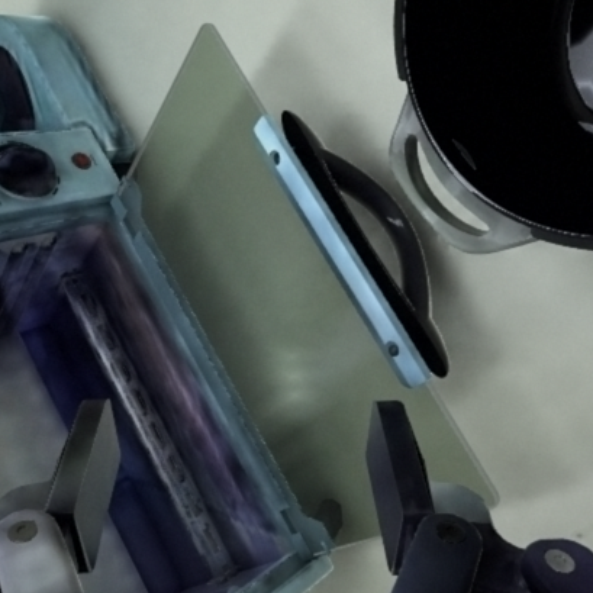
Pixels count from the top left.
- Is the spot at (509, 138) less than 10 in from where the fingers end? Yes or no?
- Yes
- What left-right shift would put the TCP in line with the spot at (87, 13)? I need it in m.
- It's 0.111 m left.
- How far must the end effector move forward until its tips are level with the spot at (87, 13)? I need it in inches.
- I'd say 13.6 in.
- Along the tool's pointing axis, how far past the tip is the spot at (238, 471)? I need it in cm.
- Around 14.6 cm forward.
